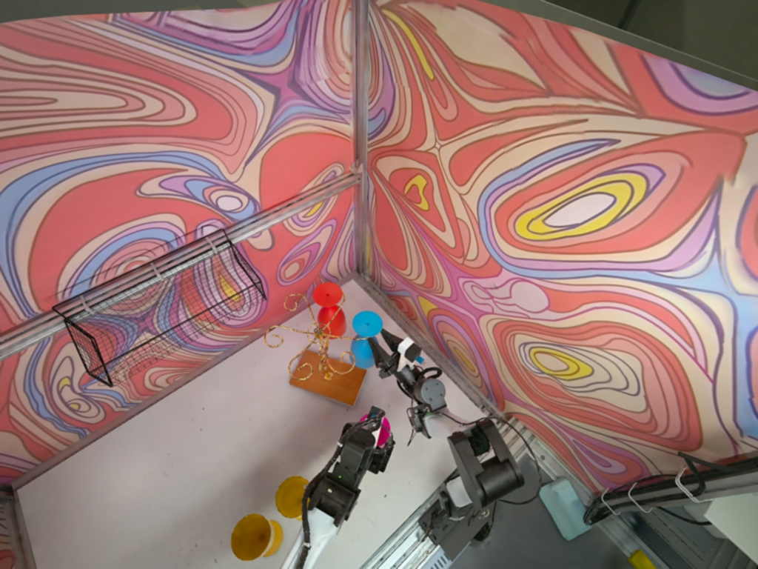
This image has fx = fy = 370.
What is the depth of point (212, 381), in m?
1.14
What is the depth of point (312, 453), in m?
1.03
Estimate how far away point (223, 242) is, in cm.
87.4
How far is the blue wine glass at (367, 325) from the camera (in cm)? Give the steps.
True size ≈ 7.4 cm
Endpoints: (352, 322), (381, 329)
Size in pixels = √((381 − 352)² + (329 − 322)²) = 30 px
Distance from the camera = focal length × true size / size in pixels = 370 × 7.4 / 30 = 91.3 cm
